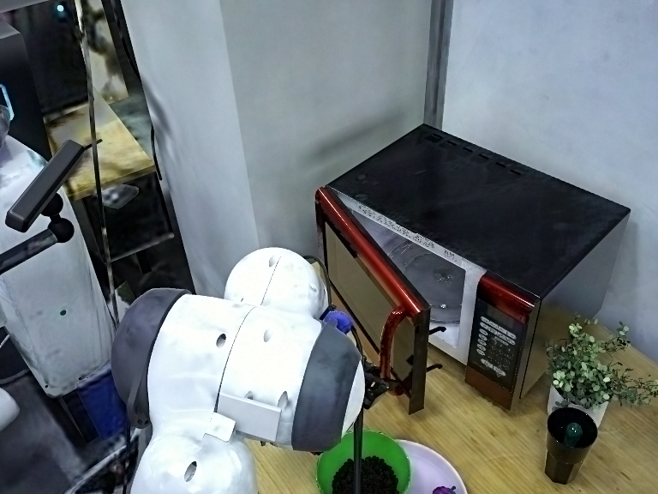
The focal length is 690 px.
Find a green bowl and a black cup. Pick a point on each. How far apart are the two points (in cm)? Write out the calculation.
Green bowl: at (398, 460), depth ≈ 117.4 cm
Black cup: at (563, 470), depth ≈ 113.6 cm
Difference across the image ≈ 26.8 cm
Depth difference = 117.4 - 113.6 = 3.8 cm
Distance = √(difference across the image² + depth difference²) = √(26.8² + 3.8²) = 27.1 cm
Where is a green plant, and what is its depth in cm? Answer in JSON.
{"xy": [588, 395], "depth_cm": 115.6}
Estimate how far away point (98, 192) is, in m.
1.28
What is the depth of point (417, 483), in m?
1.19
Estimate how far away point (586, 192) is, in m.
1.31
